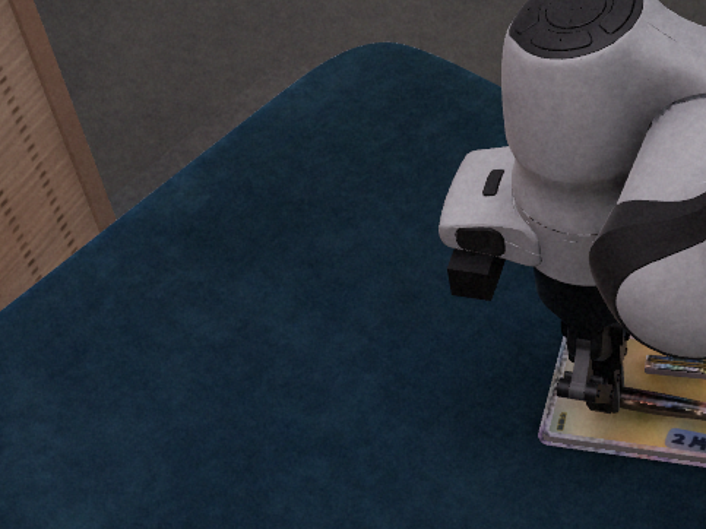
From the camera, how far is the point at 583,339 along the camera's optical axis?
1052 mm

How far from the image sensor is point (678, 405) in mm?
1131

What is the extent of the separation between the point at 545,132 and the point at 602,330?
0.182 m

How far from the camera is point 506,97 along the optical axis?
0.923 m

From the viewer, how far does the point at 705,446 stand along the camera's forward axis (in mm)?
1123

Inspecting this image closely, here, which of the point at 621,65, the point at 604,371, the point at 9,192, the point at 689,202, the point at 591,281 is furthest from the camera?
the point at 9,192

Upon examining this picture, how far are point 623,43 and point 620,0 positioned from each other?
2.7cm

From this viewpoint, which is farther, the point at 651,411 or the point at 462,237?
the point at 651,411

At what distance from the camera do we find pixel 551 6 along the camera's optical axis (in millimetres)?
900

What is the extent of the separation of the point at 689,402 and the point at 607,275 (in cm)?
30.0

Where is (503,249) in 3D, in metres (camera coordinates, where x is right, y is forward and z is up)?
(0.088, 1.010, 0.009)

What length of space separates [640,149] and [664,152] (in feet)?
0.116

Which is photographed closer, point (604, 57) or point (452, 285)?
point (604, 57)

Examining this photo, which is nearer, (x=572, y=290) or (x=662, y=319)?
(x=662, y=319)

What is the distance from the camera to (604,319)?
1.031 metres

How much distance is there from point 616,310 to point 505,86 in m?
0.140

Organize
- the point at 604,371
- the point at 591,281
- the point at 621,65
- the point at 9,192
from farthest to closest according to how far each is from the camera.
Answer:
1. the point at 9,192
2. the point at 604,371
3. the point at 591,281
4. the point at 621,65

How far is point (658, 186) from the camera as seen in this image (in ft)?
2.794

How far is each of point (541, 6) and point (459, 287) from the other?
0.201m

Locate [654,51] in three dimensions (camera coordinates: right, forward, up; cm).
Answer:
(15.3, 87.8, 10.8)

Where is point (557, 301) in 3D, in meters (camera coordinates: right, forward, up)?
(0.122, 1.033, -0.022)

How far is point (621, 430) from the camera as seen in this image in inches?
44.90

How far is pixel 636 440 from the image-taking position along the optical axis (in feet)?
3.719
